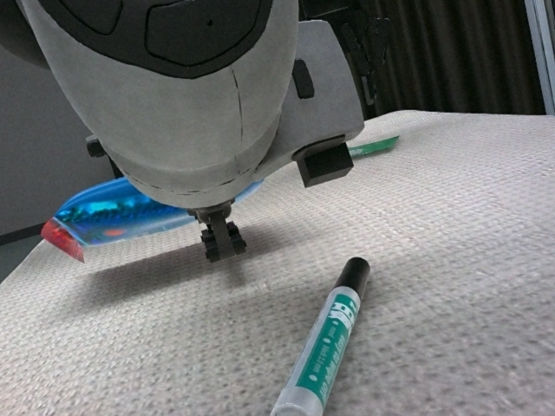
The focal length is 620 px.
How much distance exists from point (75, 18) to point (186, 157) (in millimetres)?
71

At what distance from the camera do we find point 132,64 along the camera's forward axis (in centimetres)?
16.4

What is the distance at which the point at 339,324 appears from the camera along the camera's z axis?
268 millimetres

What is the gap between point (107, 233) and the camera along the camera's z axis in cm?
46.1

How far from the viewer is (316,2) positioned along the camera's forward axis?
769mm

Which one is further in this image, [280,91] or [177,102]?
[280,91]

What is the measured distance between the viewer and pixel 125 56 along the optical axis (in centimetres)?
16.2

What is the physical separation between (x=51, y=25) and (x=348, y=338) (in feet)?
0.577

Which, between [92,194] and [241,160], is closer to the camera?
[241,160]

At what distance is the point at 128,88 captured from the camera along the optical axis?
0.170m

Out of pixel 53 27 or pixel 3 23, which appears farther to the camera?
pixel 3 23

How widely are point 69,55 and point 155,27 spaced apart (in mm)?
26

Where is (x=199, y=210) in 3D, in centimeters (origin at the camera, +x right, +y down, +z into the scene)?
(-4.7, 0.1, 36.9)

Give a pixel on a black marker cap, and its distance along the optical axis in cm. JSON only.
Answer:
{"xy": [352, 271], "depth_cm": 32.4}

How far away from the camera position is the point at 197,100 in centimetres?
17.8

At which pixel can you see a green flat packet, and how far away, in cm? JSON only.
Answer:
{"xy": [388, 142], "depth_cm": 78.4}

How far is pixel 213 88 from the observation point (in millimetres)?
176

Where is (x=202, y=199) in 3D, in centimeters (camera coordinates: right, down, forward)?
(-3.7, -0.4, 30.3)
